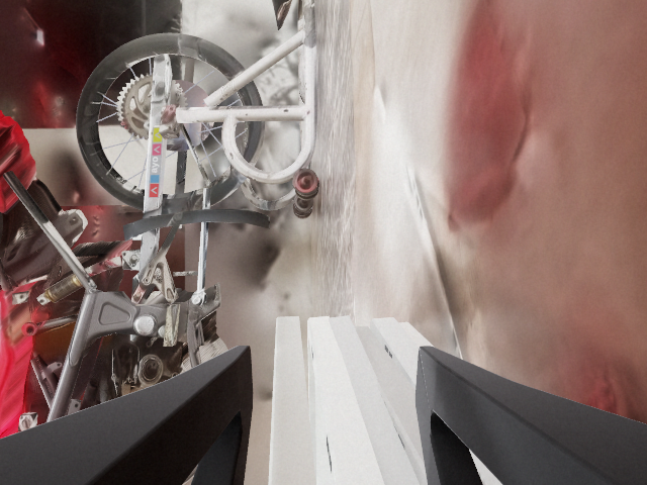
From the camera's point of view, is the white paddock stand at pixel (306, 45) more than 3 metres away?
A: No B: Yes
A: No

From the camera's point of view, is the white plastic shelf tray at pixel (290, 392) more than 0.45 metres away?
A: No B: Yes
A: No

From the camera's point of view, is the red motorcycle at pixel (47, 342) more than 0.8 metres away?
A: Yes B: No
A: Yes

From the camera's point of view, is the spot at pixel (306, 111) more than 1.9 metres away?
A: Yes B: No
B: No

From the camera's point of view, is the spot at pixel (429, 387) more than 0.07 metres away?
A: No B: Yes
B: Yes

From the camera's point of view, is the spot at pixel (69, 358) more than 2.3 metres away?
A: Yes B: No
B: No

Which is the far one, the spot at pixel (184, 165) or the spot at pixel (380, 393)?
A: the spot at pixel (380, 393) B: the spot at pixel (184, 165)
B: the spot at pixel (184, 165)

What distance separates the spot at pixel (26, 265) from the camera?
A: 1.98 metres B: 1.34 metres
B: 1.34 metres

